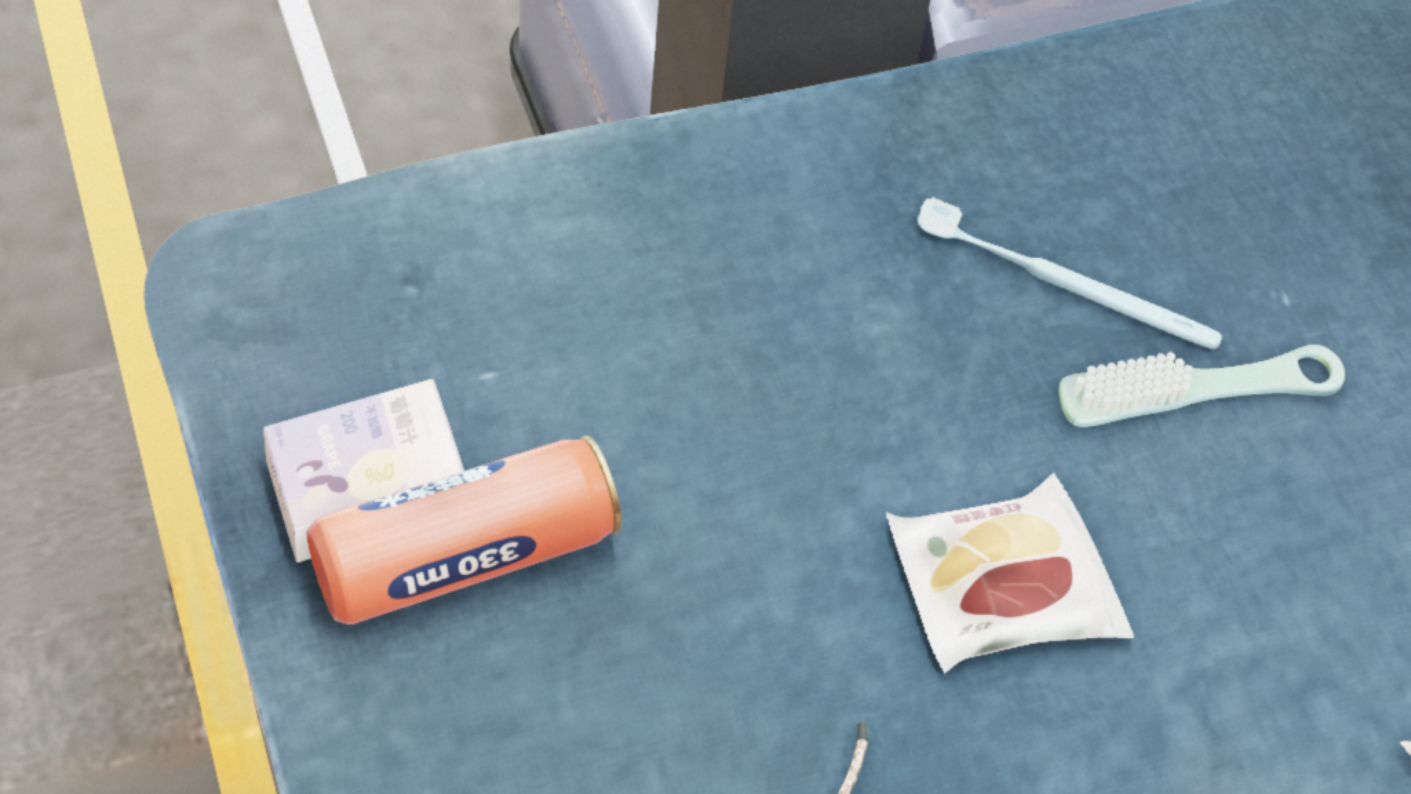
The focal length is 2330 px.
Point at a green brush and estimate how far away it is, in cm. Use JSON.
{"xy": [1123, 396], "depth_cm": 126.6}
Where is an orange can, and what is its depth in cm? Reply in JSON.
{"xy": [397, 530], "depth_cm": 114.7}
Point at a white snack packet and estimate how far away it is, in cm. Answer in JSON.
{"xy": [1028, 597], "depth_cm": 118.7}
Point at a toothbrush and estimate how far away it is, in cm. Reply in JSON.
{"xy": [943, 225], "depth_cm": 133.2}
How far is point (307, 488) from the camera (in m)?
1.184
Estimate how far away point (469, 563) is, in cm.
115.8
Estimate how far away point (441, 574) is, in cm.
115.4
